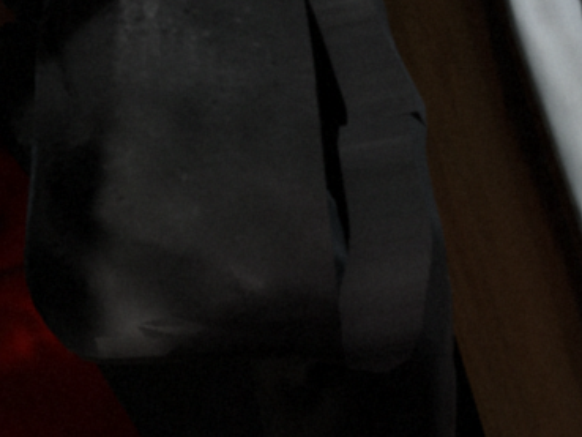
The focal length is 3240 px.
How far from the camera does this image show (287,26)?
0.807m

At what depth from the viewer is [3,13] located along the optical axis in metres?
1.156

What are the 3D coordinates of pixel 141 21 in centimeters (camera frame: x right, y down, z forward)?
(-3.7, -4.9, 80.8)

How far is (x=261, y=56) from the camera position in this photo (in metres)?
0.800

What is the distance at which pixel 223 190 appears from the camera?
2.553 feet

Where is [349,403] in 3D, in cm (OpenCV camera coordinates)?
(1.5, 4.6, 80.9)

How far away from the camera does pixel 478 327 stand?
0.900 m

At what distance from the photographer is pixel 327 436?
32.03 inches

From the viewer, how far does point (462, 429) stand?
1107 mm

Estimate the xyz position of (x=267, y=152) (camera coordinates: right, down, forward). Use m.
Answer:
(-0.006, -0.016, 0.781)

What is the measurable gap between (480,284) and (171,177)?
14.1cm

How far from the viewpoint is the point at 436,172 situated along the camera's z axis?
0.919 meters

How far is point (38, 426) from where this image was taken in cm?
110.6

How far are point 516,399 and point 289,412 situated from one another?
9.3cm
